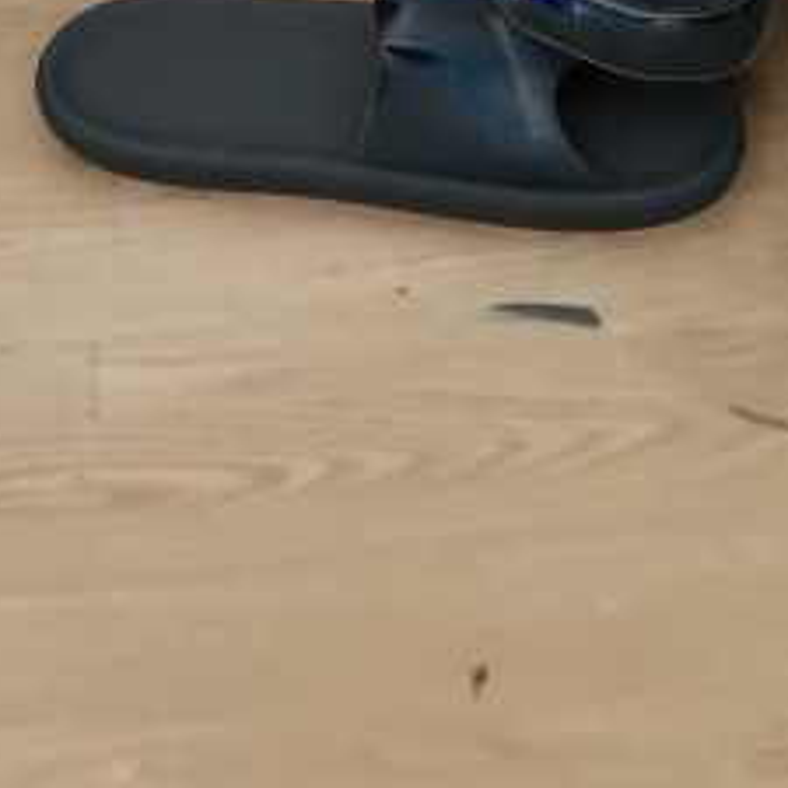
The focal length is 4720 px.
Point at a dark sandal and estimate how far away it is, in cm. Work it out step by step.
Position in the image: (218, 89)
Opposite edges: (45, 45), (745, 131)
Size in the image = √((745 - 45)² + (131 - 45)²) = 705 px
True size ≈ 27.0 cm
Depth = focal length · true size / size in the image = 4720 · 27.0 / 705 = 180.8 cm
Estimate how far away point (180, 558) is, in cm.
170.9
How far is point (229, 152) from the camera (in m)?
1.778
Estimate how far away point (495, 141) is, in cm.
174.8
